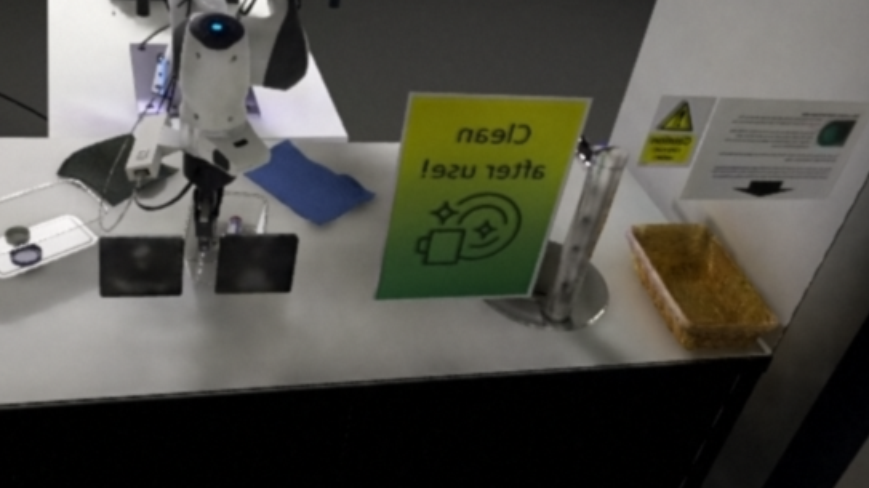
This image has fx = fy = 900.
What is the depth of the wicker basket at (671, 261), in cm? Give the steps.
Actual size ≈ 24.4 cm
Opposite edges: (651, 224), (739, 346)
Size in pixels = √((739 - 651)² + (346 - 224)²) = 150 px
Distance from the camera = focal length · actual size / size in pixels = 900 · 24.4 / 150 = 146.4 cm
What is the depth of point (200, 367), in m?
1.151
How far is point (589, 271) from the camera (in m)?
1.449
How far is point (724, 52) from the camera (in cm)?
145.1
